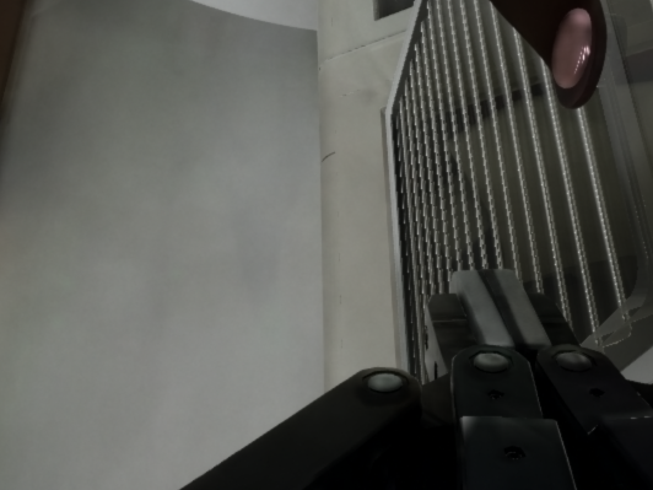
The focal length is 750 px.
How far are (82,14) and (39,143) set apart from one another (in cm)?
24.5

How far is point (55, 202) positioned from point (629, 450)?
39.72 inches

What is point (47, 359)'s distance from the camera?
88.3 centimetres

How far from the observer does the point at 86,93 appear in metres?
1.09

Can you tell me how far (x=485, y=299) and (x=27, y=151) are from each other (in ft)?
3.51

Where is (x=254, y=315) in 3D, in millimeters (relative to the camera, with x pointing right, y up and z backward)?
(-75, -73, -779)

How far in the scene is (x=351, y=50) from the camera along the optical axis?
40.7cm

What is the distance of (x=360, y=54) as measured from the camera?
0.40 metres

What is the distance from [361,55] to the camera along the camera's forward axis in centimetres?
40.1

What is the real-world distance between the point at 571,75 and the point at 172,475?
0.67 m

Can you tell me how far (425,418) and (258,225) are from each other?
72.4cm

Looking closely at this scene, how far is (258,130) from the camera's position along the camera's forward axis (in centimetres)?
90.1

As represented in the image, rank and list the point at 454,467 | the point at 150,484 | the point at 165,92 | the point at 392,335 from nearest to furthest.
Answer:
the point at 454,467 < the point at 392,335 < the point at 150,484 < the point at 165,92

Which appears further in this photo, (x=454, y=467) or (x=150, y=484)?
(x=150, y=484)

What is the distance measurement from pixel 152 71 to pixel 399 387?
1.00 meters

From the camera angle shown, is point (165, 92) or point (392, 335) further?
point (165, 92)

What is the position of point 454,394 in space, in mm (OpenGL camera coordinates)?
(19, -23, -112)

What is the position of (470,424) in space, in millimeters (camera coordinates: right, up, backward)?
(19, -23, -97)

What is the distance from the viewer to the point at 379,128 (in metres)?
0.37

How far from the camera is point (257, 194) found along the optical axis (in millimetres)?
855

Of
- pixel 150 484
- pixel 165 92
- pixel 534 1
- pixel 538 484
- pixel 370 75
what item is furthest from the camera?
pixel 165 92

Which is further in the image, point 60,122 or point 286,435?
point 60,122

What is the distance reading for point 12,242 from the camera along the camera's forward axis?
3.326ft
